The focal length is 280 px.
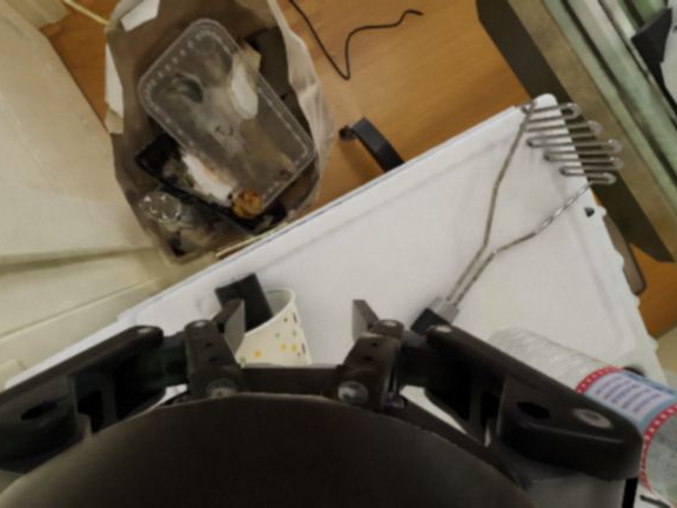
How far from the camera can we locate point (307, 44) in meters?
1.165

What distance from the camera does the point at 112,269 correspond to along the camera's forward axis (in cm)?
40.1

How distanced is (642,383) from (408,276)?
16.0 cm

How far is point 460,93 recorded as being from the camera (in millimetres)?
1344

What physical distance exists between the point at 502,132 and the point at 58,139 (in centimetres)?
99.0

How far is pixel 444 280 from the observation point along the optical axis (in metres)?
0.299

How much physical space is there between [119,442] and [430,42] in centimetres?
162.8

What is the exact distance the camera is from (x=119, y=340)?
0.087m

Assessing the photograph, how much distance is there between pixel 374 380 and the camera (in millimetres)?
65

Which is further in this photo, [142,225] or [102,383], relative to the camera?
[142,225]

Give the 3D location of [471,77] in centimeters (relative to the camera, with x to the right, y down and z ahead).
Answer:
(57.3, -78.8, 135.2)

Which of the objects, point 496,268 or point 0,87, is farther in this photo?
point 0,87

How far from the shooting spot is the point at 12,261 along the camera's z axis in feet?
0.799

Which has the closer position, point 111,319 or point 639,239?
point 111,319

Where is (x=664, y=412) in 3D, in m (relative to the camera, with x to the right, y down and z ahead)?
(0.178, 0.088, 0.183)

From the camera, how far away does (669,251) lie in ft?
1.817

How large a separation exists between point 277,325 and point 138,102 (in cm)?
41.1
